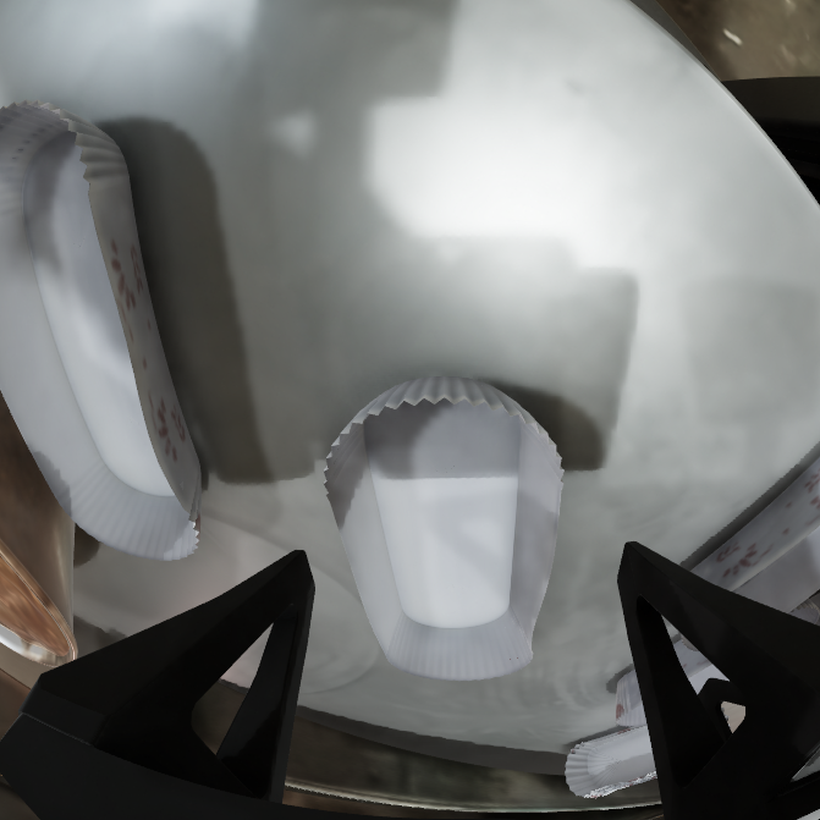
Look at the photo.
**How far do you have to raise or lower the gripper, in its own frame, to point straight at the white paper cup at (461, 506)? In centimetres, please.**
down: 1.1

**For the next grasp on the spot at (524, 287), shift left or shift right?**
right

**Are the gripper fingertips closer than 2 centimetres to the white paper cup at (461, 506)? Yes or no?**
No.

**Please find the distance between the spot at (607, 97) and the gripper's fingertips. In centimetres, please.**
12.3

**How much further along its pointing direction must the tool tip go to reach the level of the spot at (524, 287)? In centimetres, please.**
3.1

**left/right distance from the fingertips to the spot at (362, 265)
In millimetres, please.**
left: 26

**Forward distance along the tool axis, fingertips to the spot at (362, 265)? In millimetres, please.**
29

